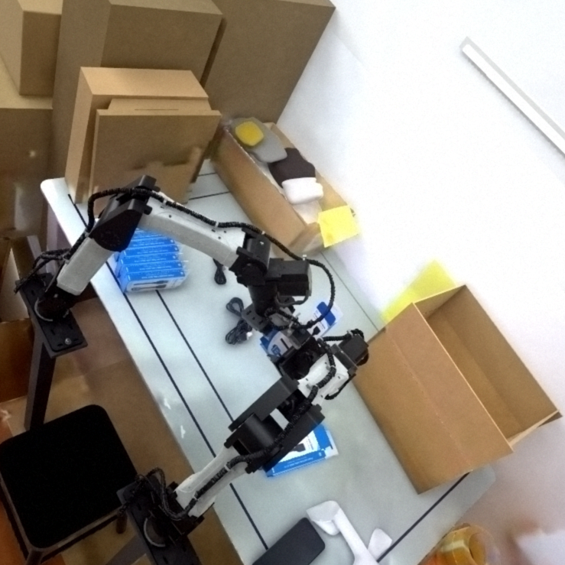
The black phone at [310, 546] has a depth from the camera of 1.093m.
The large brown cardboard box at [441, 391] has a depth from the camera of 1.189m.
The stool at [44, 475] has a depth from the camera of 1.237m.
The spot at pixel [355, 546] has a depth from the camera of 1.137m.
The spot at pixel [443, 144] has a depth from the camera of 1.334m.
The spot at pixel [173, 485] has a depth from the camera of 0.920m.
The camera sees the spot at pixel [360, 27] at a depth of 1.427m.
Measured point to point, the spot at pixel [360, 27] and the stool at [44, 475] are 1.455m apart.
